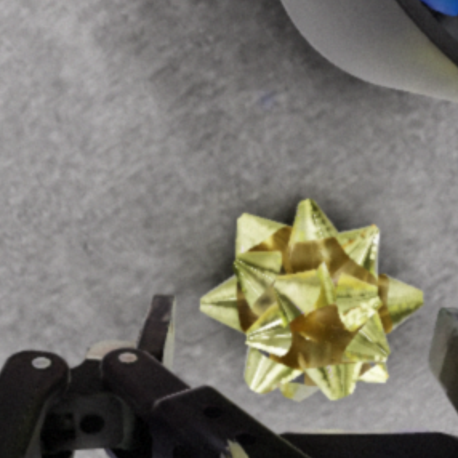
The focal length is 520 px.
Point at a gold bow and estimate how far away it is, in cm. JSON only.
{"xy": [316, 325], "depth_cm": 16.7}
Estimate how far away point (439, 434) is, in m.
0.089
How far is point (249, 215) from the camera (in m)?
0.165
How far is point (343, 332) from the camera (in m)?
0.167
